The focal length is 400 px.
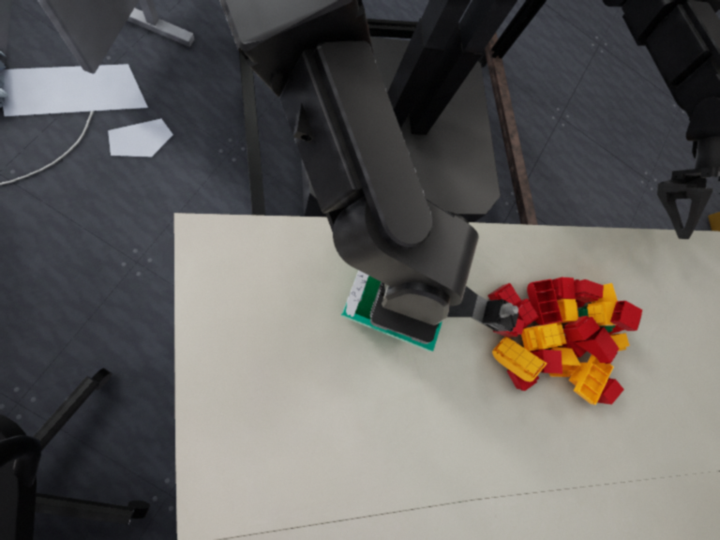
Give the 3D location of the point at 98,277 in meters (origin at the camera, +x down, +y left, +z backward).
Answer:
(0.021, 0.782, -1.197)

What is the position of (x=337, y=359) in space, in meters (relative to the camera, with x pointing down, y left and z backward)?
(0.118, 0.029, -0.528)

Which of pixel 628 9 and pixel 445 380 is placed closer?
pixel 445 380

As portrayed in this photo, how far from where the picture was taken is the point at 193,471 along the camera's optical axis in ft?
1.530

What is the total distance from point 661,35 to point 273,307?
2.439 feet

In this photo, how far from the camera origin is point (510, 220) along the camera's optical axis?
5.063 feet

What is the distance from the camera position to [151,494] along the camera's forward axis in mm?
1111

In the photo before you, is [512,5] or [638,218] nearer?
[512,5]

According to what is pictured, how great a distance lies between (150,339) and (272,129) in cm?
80.2

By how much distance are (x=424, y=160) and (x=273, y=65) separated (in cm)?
101.0

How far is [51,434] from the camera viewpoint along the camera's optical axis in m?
1.002

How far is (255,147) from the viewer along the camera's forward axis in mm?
1247

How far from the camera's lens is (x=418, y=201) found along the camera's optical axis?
28.3 cm

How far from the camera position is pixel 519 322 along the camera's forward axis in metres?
0.559

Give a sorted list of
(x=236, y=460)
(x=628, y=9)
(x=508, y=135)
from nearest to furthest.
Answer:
(x=236, y=460) → (x=628, y=9) → (x=508, y=135)

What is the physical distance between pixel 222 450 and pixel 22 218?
1156 mm

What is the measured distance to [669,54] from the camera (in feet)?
2.066

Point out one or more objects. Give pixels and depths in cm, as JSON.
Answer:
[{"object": "grey panel", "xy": [75, 27], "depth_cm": 102.1}, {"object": "large yellow block", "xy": [519, 365], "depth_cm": 54.0}, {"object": "floor paper", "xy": [50, 94], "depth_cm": 127.3}, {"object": "yellow studded block", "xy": [547, 333], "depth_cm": 56.3}, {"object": "long red block", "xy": [536, 295], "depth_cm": 58.4}]
